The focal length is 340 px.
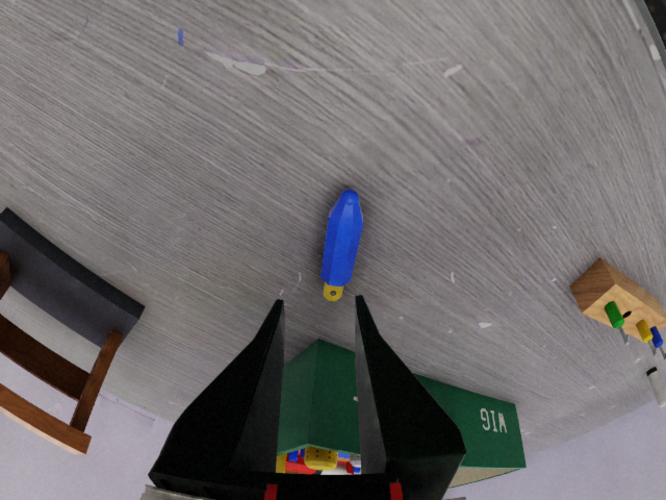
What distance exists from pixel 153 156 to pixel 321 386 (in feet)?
0.604

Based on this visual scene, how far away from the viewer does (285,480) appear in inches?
2.54

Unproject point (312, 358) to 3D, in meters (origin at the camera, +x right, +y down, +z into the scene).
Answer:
(-0.015, 0.082, 0.248)

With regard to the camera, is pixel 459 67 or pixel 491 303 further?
pixel 491 303

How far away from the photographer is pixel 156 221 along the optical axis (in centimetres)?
18.7

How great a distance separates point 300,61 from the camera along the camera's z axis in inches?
4.90

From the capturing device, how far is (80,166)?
6.33 inches

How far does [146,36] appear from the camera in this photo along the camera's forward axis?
11.4cm

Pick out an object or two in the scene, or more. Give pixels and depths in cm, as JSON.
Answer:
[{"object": "green cylindrical peg", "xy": [616, 316], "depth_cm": 16.7}, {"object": "stool", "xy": [119, 311], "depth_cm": 23.5}, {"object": "blue tapered cylinder", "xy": [338, 243], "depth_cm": 16.7}, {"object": "white cylinder", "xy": [651, 377], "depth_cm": 30.1}]

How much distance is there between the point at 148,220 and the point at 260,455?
0.504 ft

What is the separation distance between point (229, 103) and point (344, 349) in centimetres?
20.0

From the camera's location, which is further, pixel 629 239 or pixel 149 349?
pixel 149 349

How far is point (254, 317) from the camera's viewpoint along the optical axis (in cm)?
24.5

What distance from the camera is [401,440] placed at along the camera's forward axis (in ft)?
0.246

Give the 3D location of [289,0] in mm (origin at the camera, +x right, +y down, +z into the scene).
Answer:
(-17, -96, 107)

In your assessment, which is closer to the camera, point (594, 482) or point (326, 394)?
point (326, 394)

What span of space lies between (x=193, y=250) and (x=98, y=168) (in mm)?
79

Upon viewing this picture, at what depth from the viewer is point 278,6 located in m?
0.108
